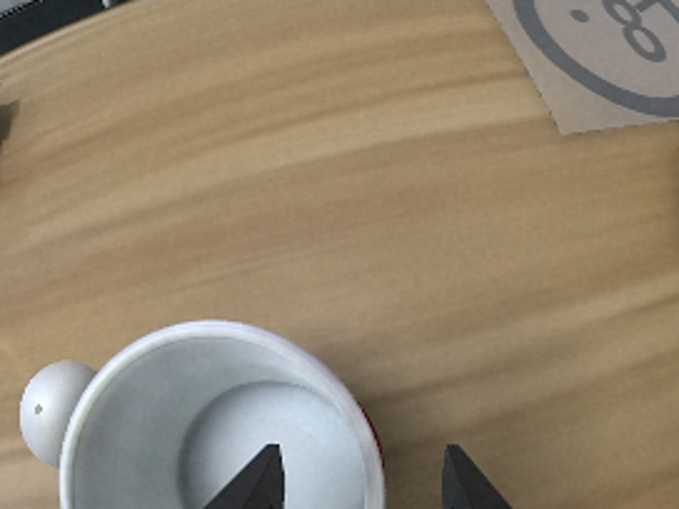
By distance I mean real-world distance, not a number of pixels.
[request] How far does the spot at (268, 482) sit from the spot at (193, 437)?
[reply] Approximately 11.5 centimetres.
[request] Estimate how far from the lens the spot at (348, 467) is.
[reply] The spot at (348, 467) sits about 18.9 centimetres away.
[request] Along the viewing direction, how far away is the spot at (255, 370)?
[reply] Approximately 17.4 centimetres.
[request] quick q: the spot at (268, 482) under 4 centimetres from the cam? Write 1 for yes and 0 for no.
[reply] 0
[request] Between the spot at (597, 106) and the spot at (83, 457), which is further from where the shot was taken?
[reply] The farther one is the spot at (597, 106).
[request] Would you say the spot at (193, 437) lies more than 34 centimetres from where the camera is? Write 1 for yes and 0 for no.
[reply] 0
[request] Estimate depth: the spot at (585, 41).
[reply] That's 28.5 centimetres.
